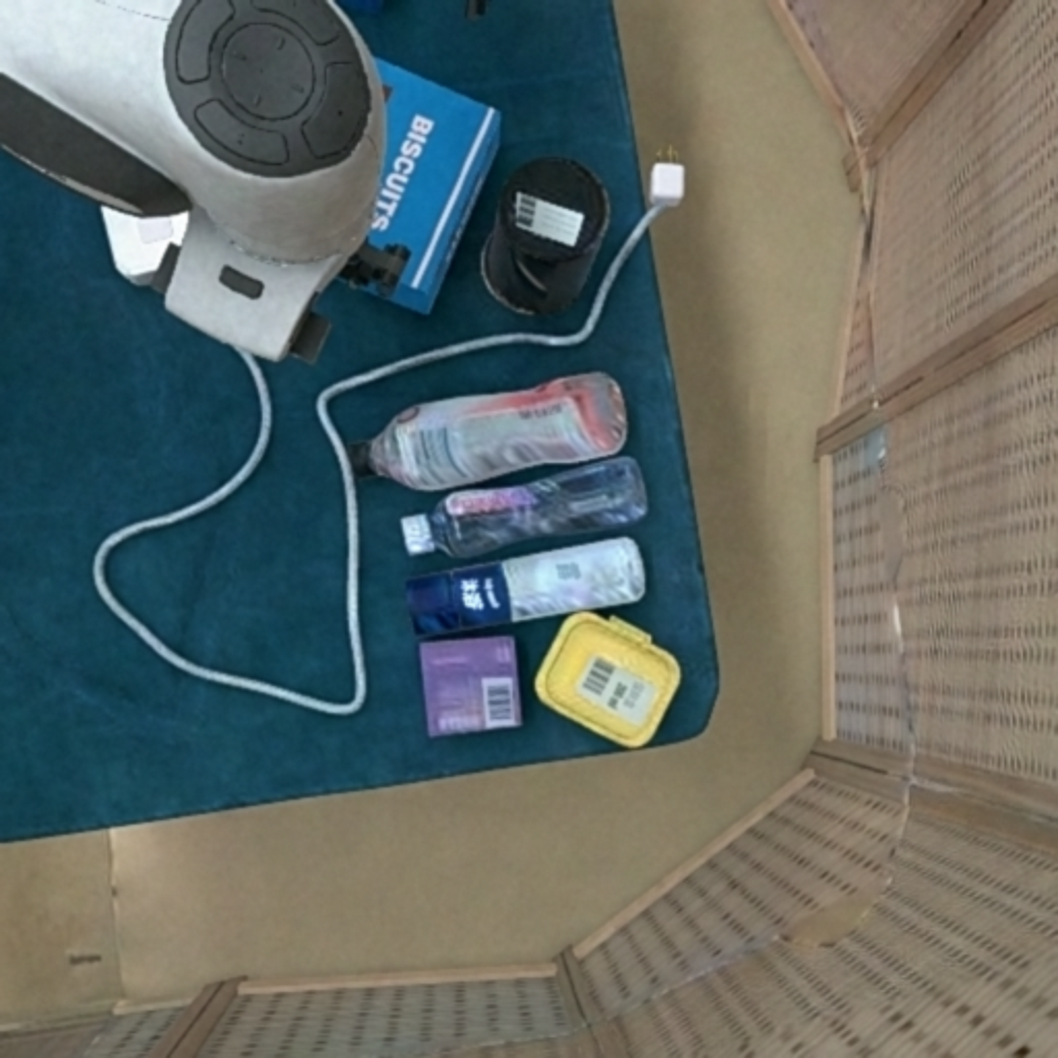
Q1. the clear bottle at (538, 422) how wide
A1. 0.060m

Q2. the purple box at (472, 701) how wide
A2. 0.070m

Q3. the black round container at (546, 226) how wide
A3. 0.078m

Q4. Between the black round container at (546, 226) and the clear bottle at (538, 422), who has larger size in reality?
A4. the clear bottle

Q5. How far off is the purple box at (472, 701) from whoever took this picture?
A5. 0.711m

